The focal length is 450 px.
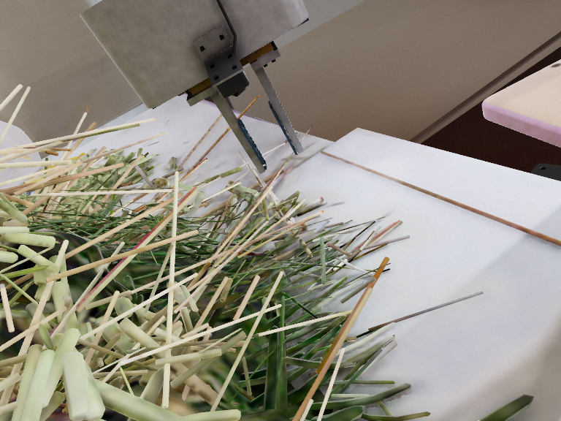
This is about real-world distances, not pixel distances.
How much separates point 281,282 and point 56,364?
0.549ft

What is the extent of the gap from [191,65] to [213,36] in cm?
3.0

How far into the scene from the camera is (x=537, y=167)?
1012mm

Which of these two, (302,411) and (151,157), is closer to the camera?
(302,411)

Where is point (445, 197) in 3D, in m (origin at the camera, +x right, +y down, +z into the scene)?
(0.118, -0.009, 0.318)

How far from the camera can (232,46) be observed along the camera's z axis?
14.07 inches

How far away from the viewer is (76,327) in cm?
24.0

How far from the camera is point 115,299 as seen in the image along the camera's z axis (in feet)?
0.776

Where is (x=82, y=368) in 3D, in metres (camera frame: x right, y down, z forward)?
(-0.075, 0.060, 0.170)

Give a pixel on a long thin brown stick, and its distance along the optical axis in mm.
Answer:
(537, 234), 261 mm

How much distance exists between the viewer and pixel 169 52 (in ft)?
1.178

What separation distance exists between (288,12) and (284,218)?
16.4 centimetres

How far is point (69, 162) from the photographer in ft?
0.672

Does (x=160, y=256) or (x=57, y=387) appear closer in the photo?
(x=57, y=387)

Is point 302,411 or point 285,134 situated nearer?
point 302,411

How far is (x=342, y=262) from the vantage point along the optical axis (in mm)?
295

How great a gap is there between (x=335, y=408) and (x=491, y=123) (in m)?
1.797

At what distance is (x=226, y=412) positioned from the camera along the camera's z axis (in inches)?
6.90
